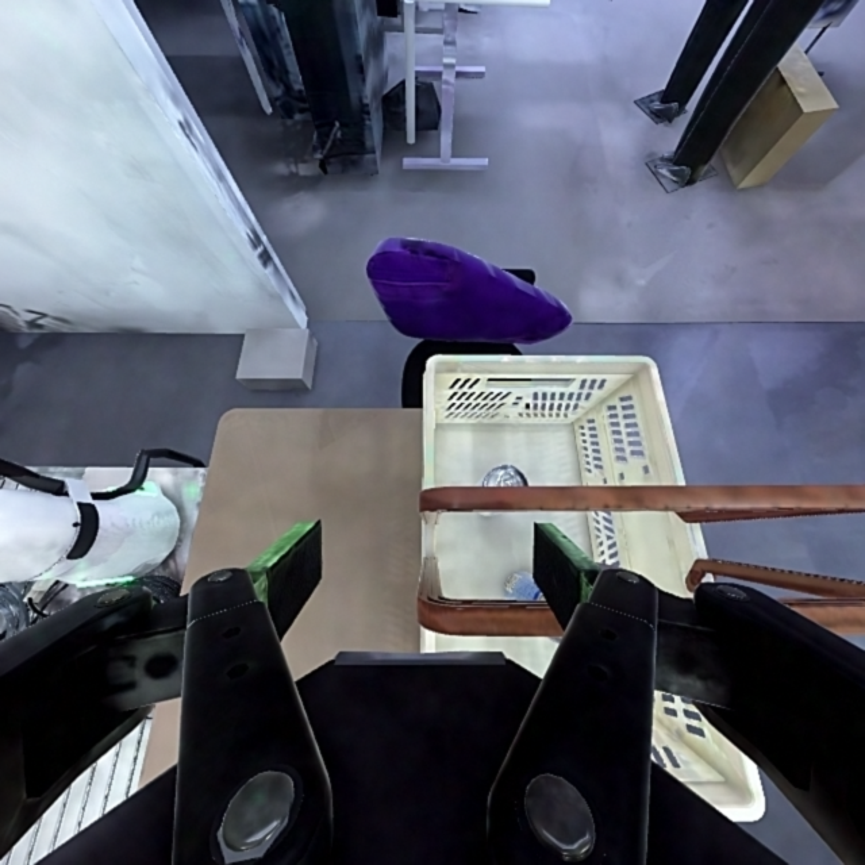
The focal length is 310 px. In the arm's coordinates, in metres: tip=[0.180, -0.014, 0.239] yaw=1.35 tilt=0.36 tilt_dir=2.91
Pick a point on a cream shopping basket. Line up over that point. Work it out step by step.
Cream shopping basket: pixel (465, 591)
Where the gripper would land: (429, 533)
Offset right in the picture: about 0.050 m
Offset up in the picture: about -0.079 m
Picture right, in the arm's axes = (cos(yaw), sin(yaw)) = (cos(1.35), sin(1.35)) = (0.219, 0.976)
Picture up, in the arm's axes = (-sin(yaw), cos(yaw)) = (-0.976, 0.219)
Move = offset right * picture right + offset up * picture up = 0.050 * (0.219, 0.976) + (-0.079) * (-0.976, 0.219) = (0.088, 0.031) m
Target = tip + move = (0.180, -0.014) + (0.088, 0.031) = (0.268, 0.017) m
Distance to move = sqrt(0.088^2 + 0.031^2) = 0.093 m
Lined up before moving (within 0.02 m)? 0.093 >= 0.02, so no
